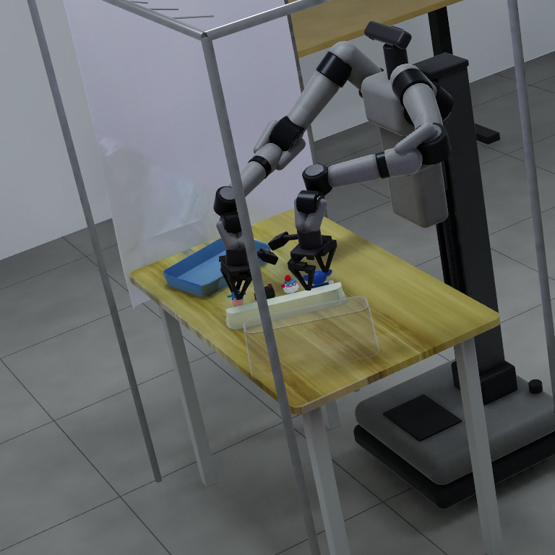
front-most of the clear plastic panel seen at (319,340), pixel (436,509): The clear plastic panel seen at (319,340)
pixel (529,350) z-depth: 15.8 ft
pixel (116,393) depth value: 16.6 ft
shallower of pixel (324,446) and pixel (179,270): Pixel (324,446)
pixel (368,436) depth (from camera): 14.2 ft
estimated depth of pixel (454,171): 12.8 ft
